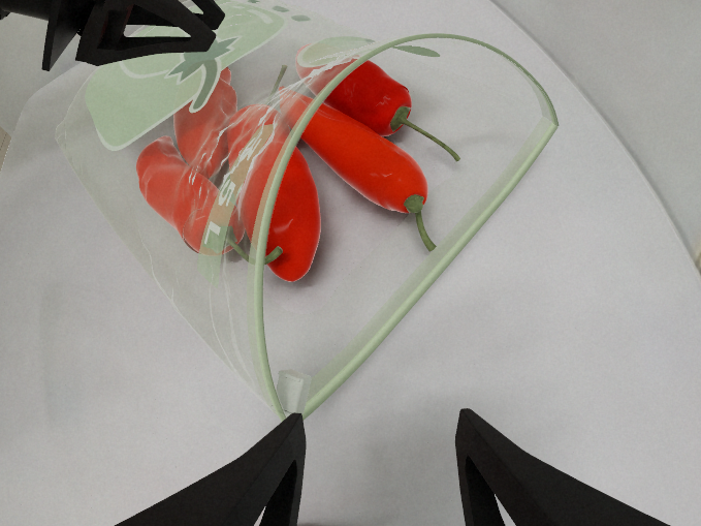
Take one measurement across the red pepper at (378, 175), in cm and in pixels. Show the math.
Real size ≈ 3.3 cm
Opposite edges: (362, 195), (401, 148)
Size in the image = √((401 − 362)² + (195 − 148)²) = 61 px
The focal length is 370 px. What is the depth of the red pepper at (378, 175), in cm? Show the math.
Depth = focal length × real size / size in the image = 370 × 3.3 / 61 = 20.0 cm
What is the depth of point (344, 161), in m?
0.190
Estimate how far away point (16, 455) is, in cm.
15.4
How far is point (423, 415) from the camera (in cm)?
18.5
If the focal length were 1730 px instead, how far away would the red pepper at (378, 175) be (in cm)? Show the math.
Depth = focal length × real size / size in the image = 1730 × 3.3 / 61 = 93.6 cm
